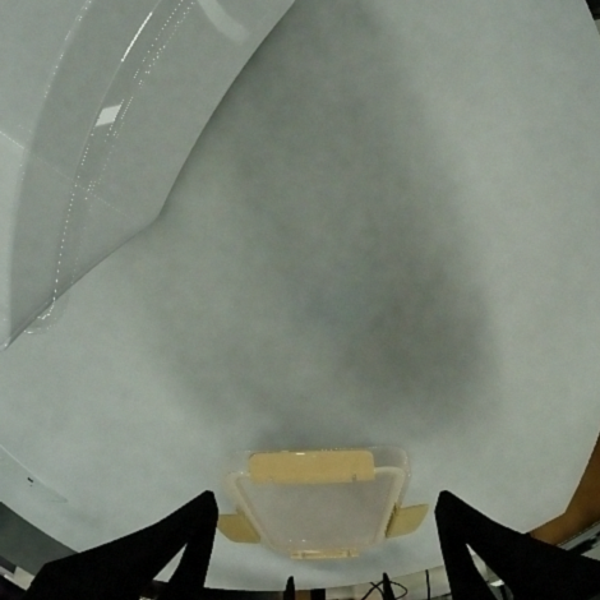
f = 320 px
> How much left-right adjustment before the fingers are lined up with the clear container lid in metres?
left by 0.004 m
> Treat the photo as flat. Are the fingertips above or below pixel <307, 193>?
below
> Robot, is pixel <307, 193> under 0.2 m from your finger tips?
yes
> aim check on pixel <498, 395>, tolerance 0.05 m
no
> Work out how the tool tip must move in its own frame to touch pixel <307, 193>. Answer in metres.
left by 0.006 m, up by 0.115 m, forward by 0.013 m
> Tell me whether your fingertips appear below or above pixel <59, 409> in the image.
below
